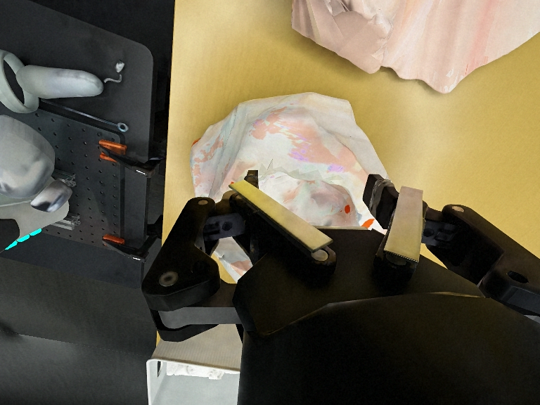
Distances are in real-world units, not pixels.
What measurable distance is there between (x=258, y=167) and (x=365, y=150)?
0.461 ft

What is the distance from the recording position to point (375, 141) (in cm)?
37.8

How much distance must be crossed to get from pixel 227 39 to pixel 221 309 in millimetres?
360

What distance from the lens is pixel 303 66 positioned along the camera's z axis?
1.072 ft

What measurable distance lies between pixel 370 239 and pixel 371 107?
1.080 ft

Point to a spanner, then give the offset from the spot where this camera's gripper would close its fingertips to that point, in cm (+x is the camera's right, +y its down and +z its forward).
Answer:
(56, 105), offset (-39.9, -15.0, 21.4)

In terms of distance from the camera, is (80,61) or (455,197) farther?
(455,197)

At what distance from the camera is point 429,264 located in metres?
0.082

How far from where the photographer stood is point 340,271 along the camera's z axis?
0.077 m

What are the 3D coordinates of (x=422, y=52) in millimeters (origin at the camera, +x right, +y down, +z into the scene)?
(199, -196, 291)

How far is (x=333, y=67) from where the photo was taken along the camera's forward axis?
326 millimetres

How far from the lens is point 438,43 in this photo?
0.918 ft

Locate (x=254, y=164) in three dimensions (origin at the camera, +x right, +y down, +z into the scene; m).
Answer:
(-0.018, -0.046, 0.270)

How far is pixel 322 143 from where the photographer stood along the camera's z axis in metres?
0.249

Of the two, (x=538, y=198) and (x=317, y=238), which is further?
(x=538, y=198)

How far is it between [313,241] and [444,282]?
0.152 feet

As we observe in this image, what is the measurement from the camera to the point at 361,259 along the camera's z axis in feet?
0.271

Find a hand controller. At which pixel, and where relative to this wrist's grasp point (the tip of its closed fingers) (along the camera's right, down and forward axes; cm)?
[52, 77], offset (-35.5, -16.8, 16.2)

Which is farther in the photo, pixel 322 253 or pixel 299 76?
pixel 299 76
